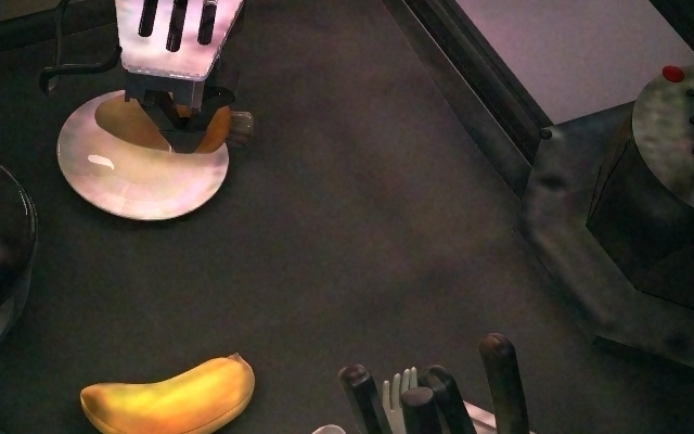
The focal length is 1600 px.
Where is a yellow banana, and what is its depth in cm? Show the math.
Position in the image: (204, 404)
Endpoints: (91, 422), (253, 386)
Span in the image = sqrt((253 - 91)^2 + (422 - 386)^2) = 166 px
Actual span ≈ 8.6 cm
Distance = focal length * actual span / span in the image = 1600 * 8.6 / 166 = 82.9 cm
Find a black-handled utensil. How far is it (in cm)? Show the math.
Position in the image: (414, 422)
Endpoints: (403, 415), (437, 408)
Span in the image = sqrt((437 - 403)^2 + (415 - 408)^2) = 35 px
Actual span ≈ 1.5 cm
Distance = focal length * actual span / span in the image = 1600 * 1.5 / 35 = 68.6 cm
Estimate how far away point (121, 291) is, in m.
0.885
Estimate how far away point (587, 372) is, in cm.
90.5
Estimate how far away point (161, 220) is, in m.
0.921
